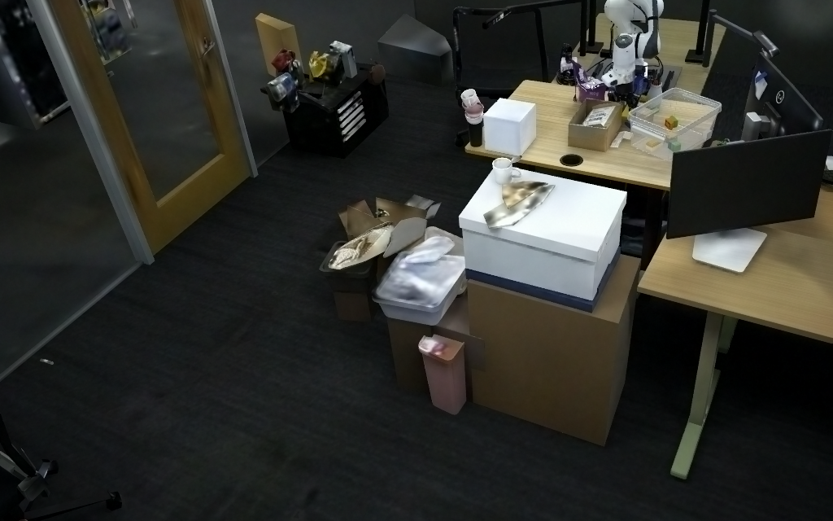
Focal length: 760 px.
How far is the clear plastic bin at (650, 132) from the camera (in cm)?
294.3
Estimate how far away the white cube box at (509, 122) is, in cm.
324.7
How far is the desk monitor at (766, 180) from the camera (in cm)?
257.7
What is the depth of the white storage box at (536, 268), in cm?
275.0
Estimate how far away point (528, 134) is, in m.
3.145
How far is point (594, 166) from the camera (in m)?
3.020
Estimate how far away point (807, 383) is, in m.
3.158
